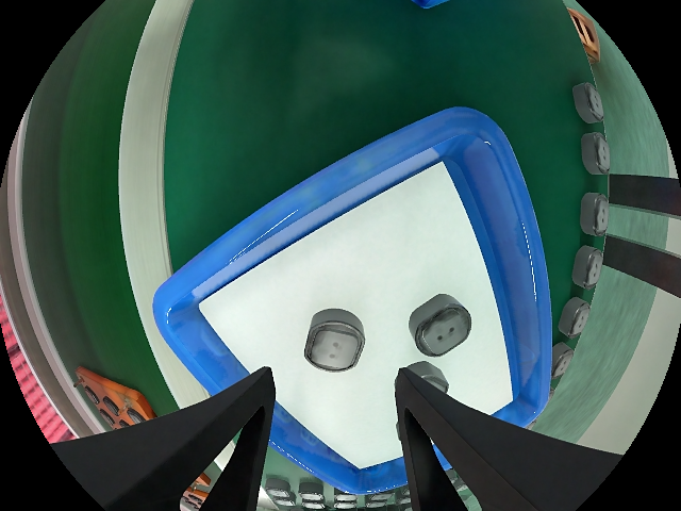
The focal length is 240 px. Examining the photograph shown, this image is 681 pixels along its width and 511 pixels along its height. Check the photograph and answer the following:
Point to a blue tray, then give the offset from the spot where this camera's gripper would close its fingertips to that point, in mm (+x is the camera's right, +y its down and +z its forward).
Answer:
[295,216], offset (-13, -59, -2)

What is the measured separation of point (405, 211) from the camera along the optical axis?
0.096 m

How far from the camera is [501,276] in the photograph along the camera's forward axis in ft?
0.338

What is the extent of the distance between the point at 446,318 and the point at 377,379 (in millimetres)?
53

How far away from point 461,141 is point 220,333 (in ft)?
0.465

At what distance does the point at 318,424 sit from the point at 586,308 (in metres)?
0.200

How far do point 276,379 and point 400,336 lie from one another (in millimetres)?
71

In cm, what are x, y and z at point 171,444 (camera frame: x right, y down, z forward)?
(-2.8, 3.2, 2.4)

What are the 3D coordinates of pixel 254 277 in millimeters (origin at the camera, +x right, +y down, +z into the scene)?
(-38, 10, 102)

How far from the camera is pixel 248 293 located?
0.342ft

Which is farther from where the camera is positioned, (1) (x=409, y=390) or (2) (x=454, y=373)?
(2) (x=454, y=373)

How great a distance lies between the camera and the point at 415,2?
0.070m

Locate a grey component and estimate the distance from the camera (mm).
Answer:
(328,343), 94 mm

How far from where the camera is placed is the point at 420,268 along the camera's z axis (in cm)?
10.1

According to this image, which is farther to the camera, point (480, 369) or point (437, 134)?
point (480, 369)

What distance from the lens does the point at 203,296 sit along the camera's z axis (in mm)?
105

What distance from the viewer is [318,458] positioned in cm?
12.2

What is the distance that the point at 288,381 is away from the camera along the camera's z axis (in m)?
0.117

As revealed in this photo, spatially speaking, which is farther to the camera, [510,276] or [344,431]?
[344,431]
